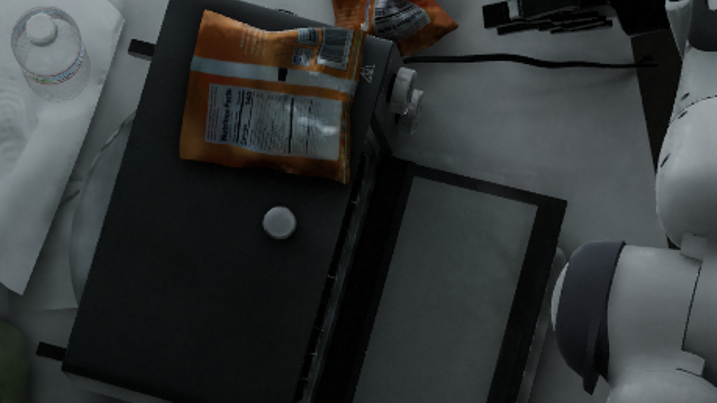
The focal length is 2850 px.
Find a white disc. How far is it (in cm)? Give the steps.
Location: (280, 227)
Opposite edges: (262, 222), (294, 222)
Apparent span = 294 - 262 = 32 px
True span ~ 2.8 cm
Depth = focal length * true span / apparent span = 2850 * 2.8 / 32 = 249.4 cm
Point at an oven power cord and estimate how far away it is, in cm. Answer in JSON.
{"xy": [525, 60], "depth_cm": 266.2}
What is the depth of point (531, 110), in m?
2.704
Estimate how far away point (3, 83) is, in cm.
269.9
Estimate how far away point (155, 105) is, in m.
2.492
